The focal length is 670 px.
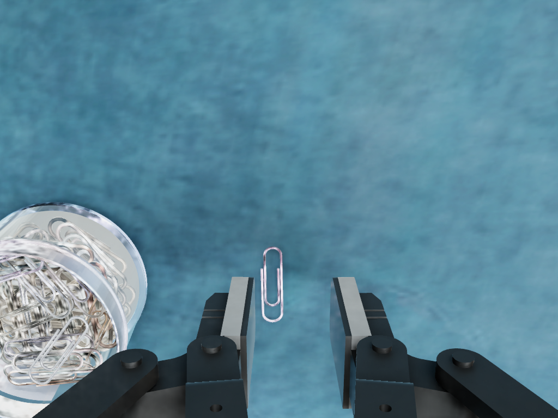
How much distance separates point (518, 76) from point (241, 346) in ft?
0.386

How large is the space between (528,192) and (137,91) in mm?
130

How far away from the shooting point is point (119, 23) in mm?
199

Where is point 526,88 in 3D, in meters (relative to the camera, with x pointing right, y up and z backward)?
(0.076, 0.037, -0.205)

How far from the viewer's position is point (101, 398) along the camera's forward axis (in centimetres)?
14.2

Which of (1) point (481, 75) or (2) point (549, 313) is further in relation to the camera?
(2) point (549, 313)

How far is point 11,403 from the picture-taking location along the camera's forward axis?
20.5cm

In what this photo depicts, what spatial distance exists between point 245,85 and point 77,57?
0.170ft

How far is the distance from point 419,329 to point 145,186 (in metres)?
0.107

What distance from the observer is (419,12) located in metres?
0.198

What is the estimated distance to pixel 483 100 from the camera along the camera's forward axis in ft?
0.678

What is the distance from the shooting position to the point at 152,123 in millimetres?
209

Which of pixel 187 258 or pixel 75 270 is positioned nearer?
pixel 75 270

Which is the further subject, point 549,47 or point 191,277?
point 191,277

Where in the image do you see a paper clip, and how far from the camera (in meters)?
[278, 277], 0.226 meters

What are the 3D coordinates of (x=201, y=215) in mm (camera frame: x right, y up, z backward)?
(-26, -2, -220)

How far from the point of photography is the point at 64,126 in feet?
0.688

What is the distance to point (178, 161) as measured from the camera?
0.701 ft
